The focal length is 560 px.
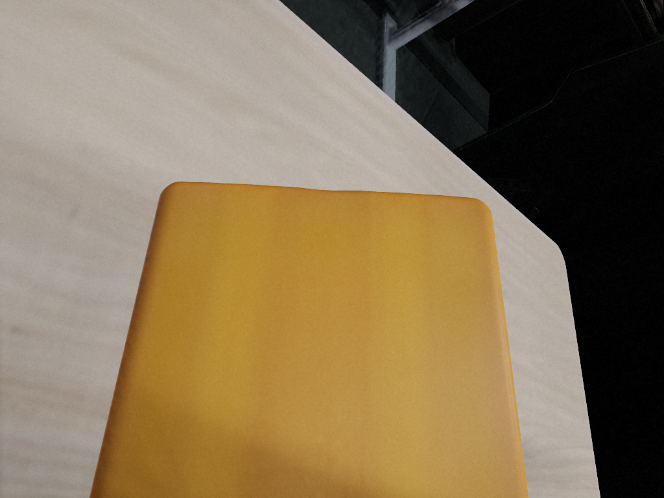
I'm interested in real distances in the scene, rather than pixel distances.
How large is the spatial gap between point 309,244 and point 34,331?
0.474 ft

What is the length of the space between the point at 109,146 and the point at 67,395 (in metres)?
0.11

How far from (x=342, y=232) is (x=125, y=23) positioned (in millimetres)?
220

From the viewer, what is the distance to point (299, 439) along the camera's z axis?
0.09 metres

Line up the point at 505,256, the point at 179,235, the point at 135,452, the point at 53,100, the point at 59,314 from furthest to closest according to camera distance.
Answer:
the point at 505,256
the point at 53,100
the point at 59,314
the point at 179,235
the point at 135,452

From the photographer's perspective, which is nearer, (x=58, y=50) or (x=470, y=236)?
(x=470, y=236)

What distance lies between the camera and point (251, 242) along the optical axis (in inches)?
4.29

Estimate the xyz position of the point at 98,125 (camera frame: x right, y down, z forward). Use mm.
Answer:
(-103, -54, 248)

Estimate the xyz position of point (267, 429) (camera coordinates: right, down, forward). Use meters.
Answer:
(-0.010, 0.029, 0.092)

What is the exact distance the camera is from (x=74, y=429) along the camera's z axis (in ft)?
0.68

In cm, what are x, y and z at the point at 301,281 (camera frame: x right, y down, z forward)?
(-0.6, 0.6, 10.5)

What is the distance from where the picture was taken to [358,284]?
0.11m

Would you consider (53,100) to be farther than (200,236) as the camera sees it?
Yes

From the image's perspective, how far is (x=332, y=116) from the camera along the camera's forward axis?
1.273 feet

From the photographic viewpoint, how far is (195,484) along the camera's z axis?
8.7 centimetres

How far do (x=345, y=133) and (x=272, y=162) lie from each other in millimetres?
85

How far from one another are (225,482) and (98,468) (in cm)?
2.0

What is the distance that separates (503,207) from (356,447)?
524mm

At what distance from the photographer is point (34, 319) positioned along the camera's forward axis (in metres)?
0.21

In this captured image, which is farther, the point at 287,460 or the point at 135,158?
the point at 135,158

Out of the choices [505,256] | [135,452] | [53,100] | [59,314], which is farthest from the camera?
[505,256]

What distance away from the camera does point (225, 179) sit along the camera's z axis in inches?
11.66

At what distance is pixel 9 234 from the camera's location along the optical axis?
0.680 feet
